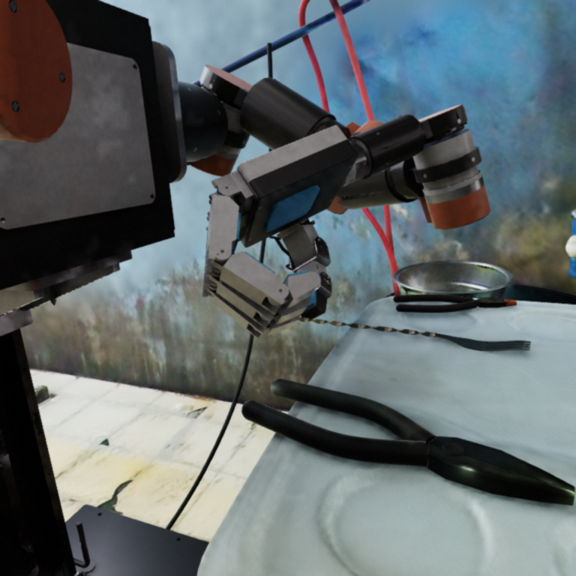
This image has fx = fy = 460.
Measured from the camera, the surface at column 443, row 205 is 0.5 metres away.
From the lens, the small pliers at column 459, row 300 is about 0.5 metres away.
The distance between the lens and the surface at column 157, row 434 is 2.0 metres.
The camera sees the black pliers at column 501, row 465 at a depth of 0.2 metres.
The distance between the lens and the surface at column 499, row 73 is 1.5 metres.
The distance between the lens and the surface at column 202, row 436 is 2.0 metres.
Of the surface at column 406, row 2 and the surface at column 169, row 427, the one with the larger depth is the surface at column 169, row 427.
In this image, the depth of the surface at column 218, row 353 is roughly 2.2 metres.
